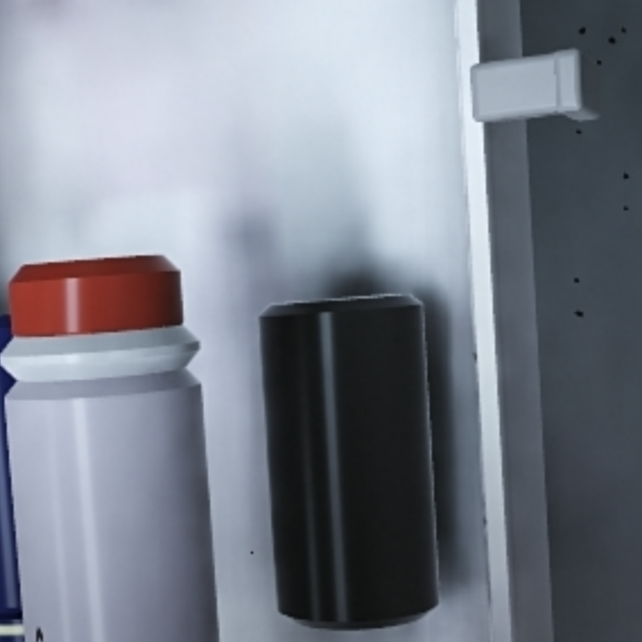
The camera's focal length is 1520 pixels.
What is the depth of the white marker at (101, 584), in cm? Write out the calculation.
True span ≈ 1.5 cm
Endpoints: (20, 590), (214, 577)
Span in pixels = √((214 - 20)² + (590 - 577)²) = 194 px
Distance = focal length · true span / span in pixels = 1520 · 1.5 / 194 = 11.8 cm
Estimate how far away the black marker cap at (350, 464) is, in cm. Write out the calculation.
True span ≈ 3.0 cm
Endpoints: (339, 298), (361, 630)
Span in pixels = √((361 - 339)² + (630 - 298)²) = 333 px
Distance = focal length · true span / span in pixels = 1520 · 3.0 / 333 = 13.7 cm
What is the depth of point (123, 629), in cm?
11.1
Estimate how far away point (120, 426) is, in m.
0.11
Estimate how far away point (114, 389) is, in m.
0.11
